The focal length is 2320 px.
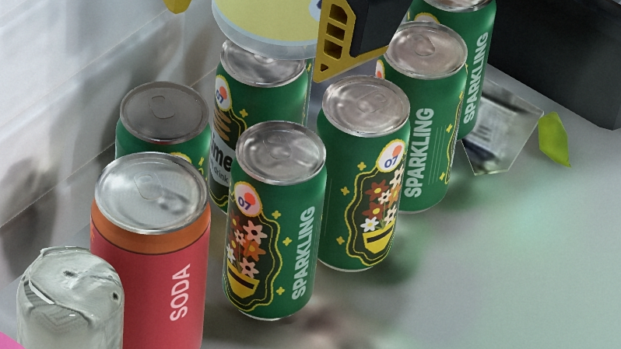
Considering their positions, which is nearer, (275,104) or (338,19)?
(338,19)

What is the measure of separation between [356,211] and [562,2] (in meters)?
0.217

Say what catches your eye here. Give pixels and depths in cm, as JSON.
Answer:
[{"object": "green can", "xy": [273, 253], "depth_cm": 137.3}, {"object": "yellow-green scrap", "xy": [556, 145], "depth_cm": 153.3}]

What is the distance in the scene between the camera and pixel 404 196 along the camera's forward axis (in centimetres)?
148.0

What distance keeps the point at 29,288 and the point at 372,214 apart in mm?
242

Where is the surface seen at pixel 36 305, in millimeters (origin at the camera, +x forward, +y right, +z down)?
(1266, -149, 71)

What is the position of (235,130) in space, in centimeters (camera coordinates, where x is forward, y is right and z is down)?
(142.4, -4.6, -2.7)

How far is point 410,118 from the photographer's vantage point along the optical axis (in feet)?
4.704

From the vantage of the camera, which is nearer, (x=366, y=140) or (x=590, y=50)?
(x=366, y=140)

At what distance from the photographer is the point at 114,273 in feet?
4.229

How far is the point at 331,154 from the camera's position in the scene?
1.389 metres

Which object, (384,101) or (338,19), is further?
(384,101)

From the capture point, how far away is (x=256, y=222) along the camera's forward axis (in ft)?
4.459

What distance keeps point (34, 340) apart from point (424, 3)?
0.358 meters

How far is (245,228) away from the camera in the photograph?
4.486ft

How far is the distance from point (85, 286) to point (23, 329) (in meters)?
0.042

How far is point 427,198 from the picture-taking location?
1.485 metres

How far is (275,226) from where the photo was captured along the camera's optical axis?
4.454 feet
